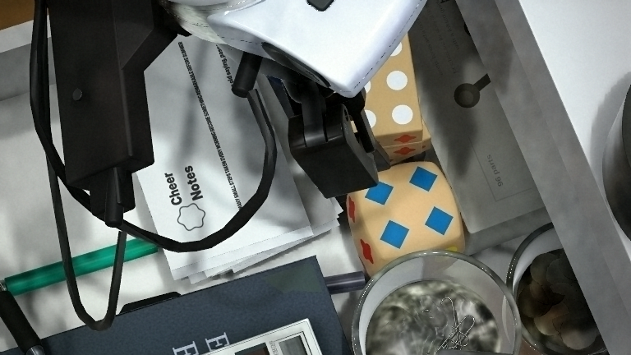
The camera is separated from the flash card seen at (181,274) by 111.0 centimeters.
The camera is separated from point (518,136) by 106.9 centimeters.
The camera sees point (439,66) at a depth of 115.1 centimeters.
